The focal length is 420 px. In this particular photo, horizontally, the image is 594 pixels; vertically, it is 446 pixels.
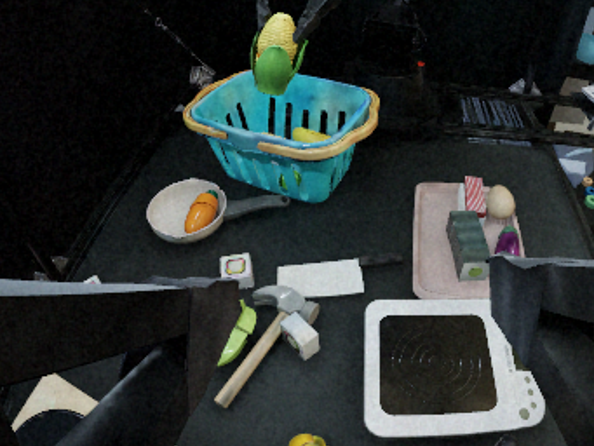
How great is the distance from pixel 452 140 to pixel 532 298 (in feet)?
2.268

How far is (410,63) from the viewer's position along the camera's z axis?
2.144 ft

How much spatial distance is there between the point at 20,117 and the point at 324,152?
388 millimetres

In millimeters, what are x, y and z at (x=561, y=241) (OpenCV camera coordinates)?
(375, 34, 508)

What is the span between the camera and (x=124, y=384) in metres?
0.074

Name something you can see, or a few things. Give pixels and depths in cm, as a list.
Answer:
- toy cleaver [291, 276]: 51.3 cm
- white sushi slice [300, 340]: 41.0 cm
- toy corn cob [270, 79]: 38.1 cm
- toy frying pan [169, 223]: 59.2 cm

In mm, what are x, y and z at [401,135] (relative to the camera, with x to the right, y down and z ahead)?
(181, -152, 692)

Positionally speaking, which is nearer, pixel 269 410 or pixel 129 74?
pixel 269 410

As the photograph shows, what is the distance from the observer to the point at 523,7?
0.680m

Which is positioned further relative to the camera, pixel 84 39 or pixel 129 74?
pixel 129 74

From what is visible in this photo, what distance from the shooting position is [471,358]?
37.6 centimetres

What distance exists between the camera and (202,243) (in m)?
0.569

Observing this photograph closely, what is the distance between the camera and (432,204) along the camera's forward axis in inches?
22.94

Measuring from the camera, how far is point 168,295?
0.072 m

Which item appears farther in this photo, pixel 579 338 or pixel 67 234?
pixel 67 234

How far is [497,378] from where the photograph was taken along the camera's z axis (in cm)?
35.5

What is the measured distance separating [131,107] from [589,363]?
29.41 inches

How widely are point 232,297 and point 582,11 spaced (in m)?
1.034
